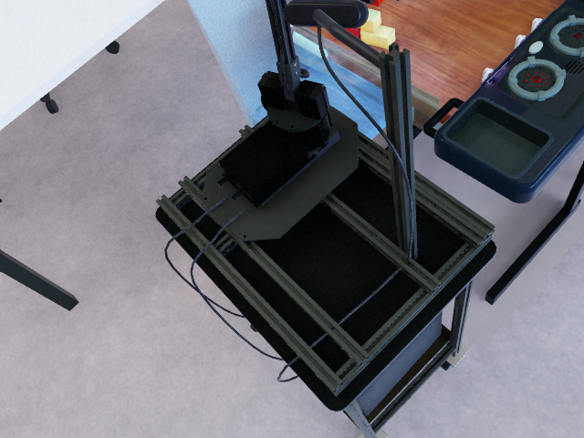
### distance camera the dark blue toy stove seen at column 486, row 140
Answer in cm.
85.6 cm

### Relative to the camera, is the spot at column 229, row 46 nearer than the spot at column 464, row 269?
No

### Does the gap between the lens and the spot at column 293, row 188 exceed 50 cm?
Yes

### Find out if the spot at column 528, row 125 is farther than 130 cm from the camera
No

